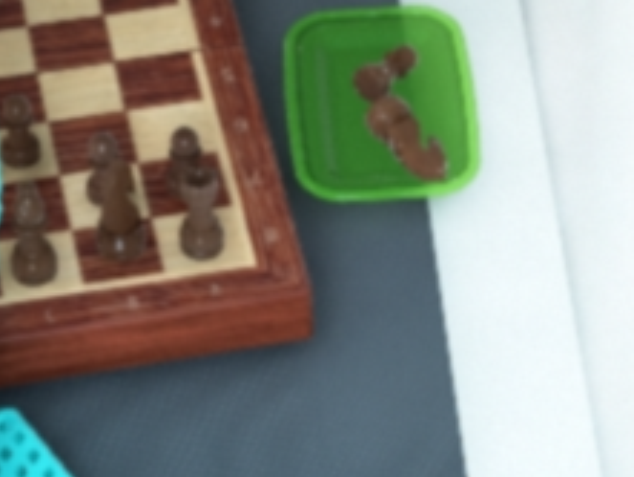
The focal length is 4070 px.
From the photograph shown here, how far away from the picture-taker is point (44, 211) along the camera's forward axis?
1544mm

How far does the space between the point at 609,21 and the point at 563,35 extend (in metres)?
0.159

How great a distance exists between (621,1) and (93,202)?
308mm

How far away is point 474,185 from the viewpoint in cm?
158.9

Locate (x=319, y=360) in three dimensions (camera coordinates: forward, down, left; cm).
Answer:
(151.8, 4.6, -0.1)

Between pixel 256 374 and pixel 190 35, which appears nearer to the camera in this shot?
pixel 256 374

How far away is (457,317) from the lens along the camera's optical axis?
1.535 meters

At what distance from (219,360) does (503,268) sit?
0.388 ft

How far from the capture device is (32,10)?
5.354 feet

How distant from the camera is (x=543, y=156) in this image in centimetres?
160.1

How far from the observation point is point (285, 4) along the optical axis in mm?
1671

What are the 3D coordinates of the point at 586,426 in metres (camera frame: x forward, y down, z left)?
(1.491, 0.069, -0.099)

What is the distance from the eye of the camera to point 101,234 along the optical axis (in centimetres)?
152.0

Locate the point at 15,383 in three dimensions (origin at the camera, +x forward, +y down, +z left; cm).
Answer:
(151.1, 5.4, 11.2)

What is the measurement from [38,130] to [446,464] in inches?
8.74

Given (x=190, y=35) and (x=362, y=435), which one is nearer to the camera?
(x=362, y=435)

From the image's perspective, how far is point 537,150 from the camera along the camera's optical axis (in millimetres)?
1603

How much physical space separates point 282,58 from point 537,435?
0.234 m

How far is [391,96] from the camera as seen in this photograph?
1.595m

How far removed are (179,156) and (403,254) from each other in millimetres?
95
